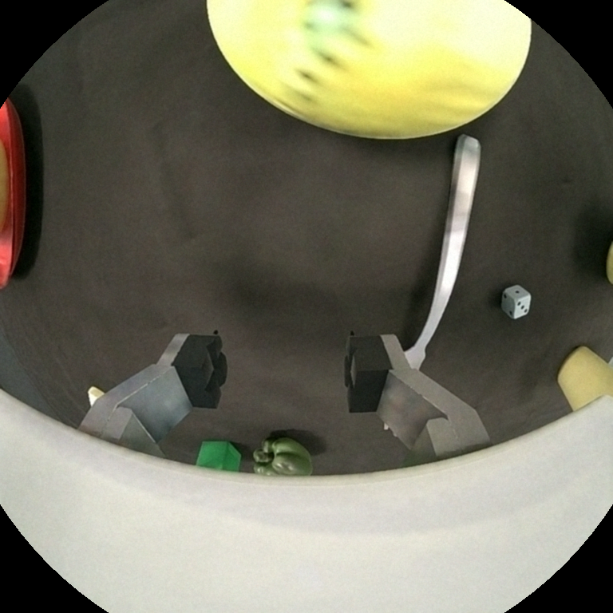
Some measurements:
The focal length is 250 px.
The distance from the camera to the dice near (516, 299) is 120 millimeters.
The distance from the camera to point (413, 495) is 25 millimeters.
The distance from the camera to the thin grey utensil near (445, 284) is 121 millimeters.
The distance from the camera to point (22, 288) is 132 millimeters.
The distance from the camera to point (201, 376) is 61 millimeters.
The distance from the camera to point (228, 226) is 118 millimeters.
